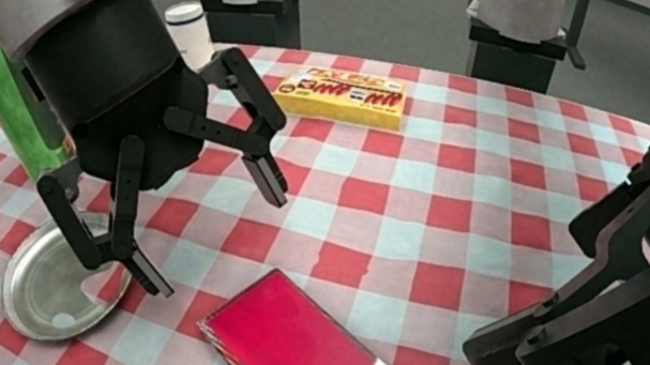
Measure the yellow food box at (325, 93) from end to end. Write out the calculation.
Physical span ≈ 14.7 cm
Endpoints: (279, 86), (403, 107)
Span in pixels = sqrt((403 - 279)^2 + (107 - 86)^2) = 126 px
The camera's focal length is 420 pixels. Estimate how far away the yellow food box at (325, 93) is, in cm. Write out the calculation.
Distance from the camera = focal length * physical span / span in pixels = 420 * 14.7 / 126 = 49.0 cm
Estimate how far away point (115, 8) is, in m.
0.163
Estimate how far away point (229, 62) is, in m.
0.226
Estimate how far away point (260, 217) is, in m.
0.373
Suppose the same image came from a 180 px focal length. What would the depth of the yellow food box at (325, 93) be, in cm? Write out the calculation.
Distance from the camera = focal length * physical span / span in pixels = 180 * 14.7 / 126 = 21.0 cm
